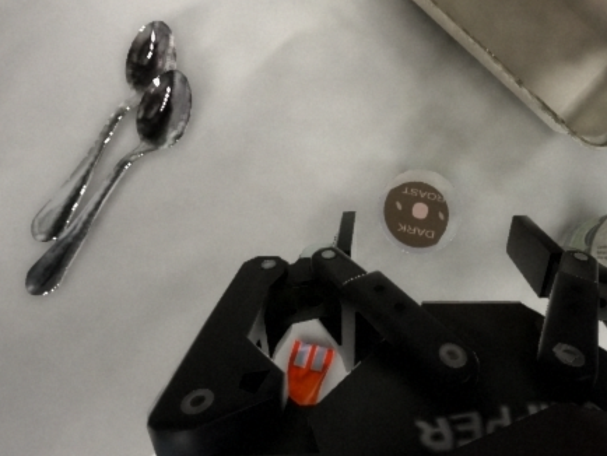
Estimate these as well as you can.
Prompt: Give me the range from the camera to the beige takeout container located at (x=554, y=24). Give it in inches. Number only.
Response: 8.4

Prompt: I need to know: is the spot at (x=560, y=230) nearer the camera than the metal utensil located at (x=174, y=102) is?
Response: Yes.

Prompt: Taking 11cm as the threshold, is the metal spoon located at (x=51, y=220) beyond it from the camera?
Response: Yes.

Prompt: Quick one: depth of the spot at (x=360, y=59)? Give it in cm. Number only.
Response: 24.6

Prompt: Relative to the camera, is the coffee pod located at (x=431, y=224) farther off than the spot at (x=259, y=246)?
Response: No.

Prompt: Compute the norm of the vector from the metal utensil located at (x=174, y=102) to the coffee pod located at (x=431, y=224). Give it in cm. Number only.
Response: 19.7

